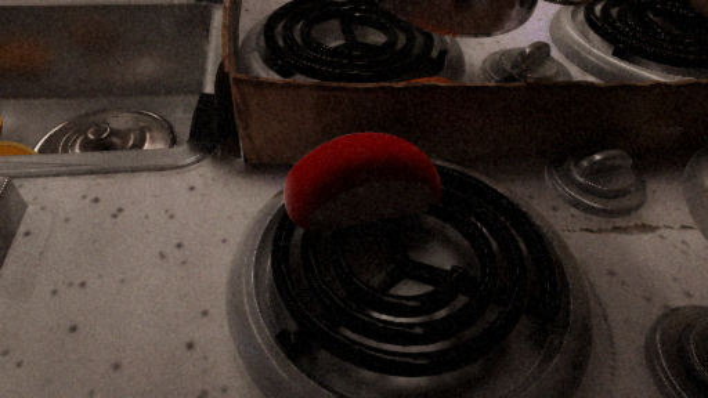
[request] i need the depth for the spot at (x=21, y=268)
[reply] About 0.188 m from the camera.
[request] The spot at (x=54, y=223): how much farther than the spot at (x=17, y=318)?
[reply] 0.030 m, approximately.
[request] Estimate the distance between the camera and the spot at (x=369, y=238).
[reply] It's roughly 0.199 m from the lens.
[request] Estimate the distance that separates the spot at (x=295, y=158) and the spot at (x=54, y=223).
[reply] My estimate is 0.100 m.
